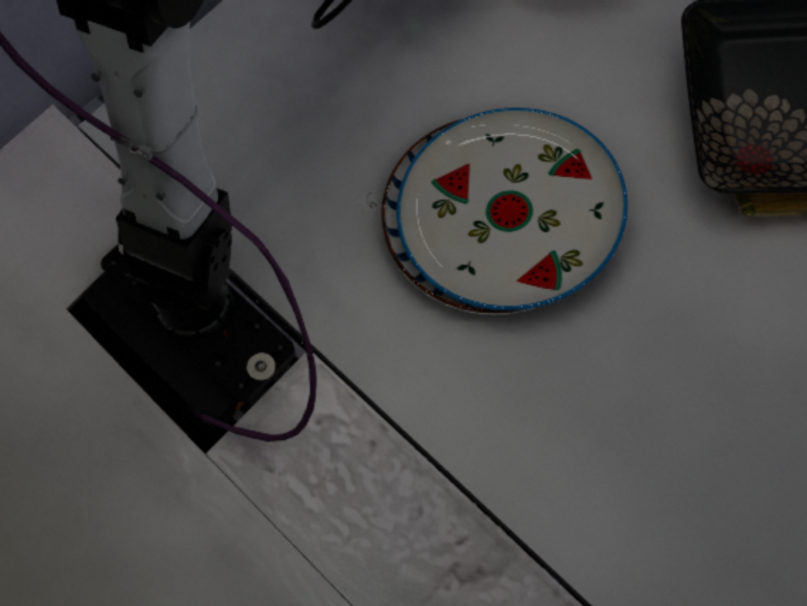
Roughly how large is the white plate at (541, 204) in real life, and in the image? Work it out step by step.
Real size ≈ 20.2 cm
Opposite edges: (396, 208), (627, 208)
Size in pixels = 627 − 396 = 231 px
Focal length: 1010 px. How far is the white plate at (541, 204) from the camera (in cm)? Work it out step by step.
Distance from the camera = focal length × real size / size in pixels = 1010 × 20.2 / 231 = 88.3 cm
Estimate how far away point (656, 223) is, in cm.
90.9
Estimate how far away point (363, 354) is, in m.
0.900
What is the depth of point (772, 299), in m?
0.870
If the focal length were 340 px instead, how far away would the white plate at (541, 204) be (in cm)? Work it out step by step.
Distance from the camera = focal length × real size / size in pixels = 340 × 20.2 / 231 = 29.7 cm
